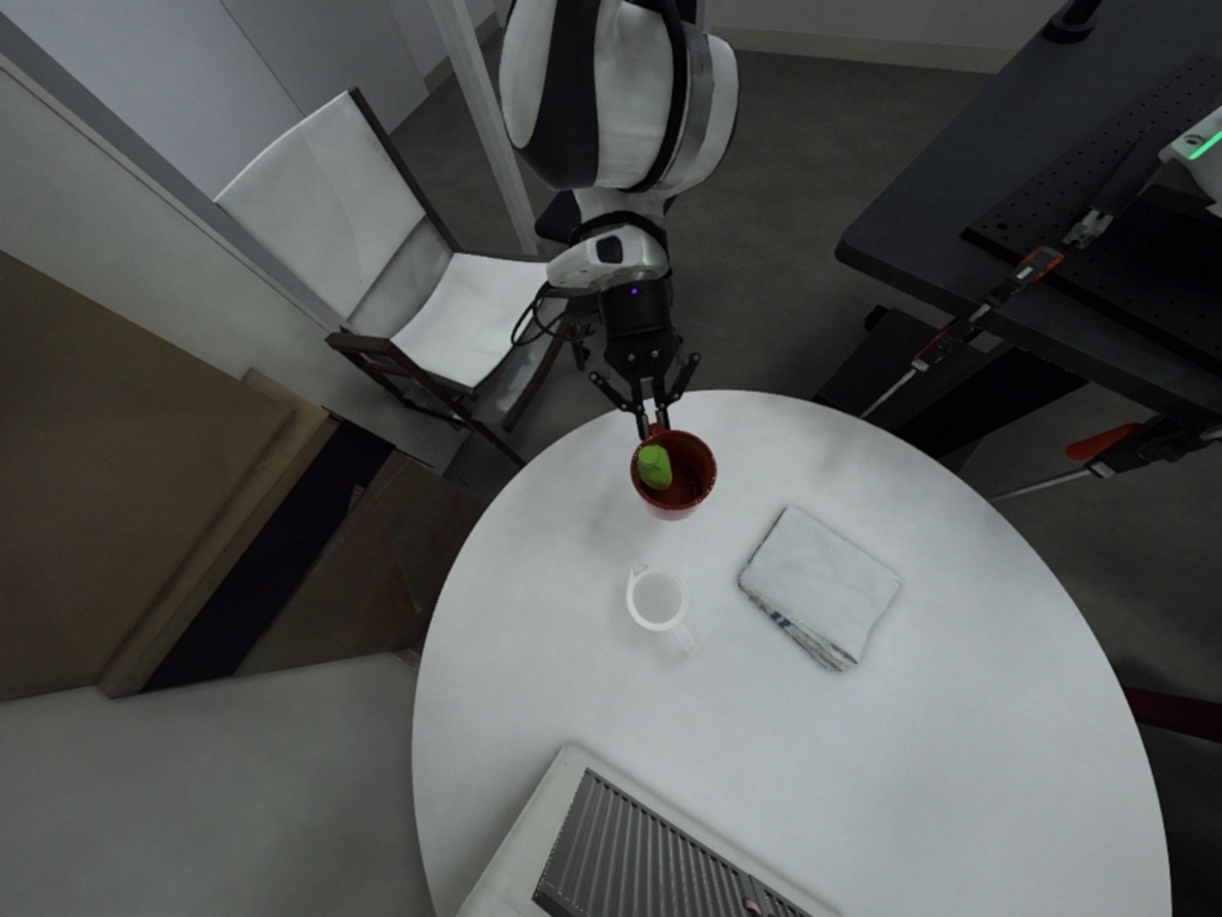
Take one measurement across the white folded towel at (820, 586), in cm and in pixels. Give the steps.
Actual size ≈ 15.4 cm
Opposite edges: (788, 634), (849, 543)
Size in pixels = √((849 - 788)² + (634 - 543)²) = 110 px
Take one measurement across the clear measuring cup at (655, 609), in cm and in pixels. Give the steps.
Actual size ≈ 7.6 cm
Opposite edges: (631, 615), (688, 603)
Size in pixels = √((688 - 631)² + (615 - 603)²) = 58 px
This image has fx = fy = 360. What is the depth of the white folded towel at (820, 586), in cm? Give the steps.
Depth = focal length · actual size / size in pixels = 360 · 15.4 / 110 = 50.4 cm
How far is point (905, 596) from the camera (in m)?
0.50
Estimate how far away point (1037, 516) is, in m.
1.18
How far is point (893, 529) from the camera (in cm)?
53.4
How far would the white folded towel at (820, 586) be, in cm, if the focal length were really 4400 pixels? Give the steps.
Depth = focal length · actual size / size in pixels = 4400 · 15.4 / 110 = 616.0 cm
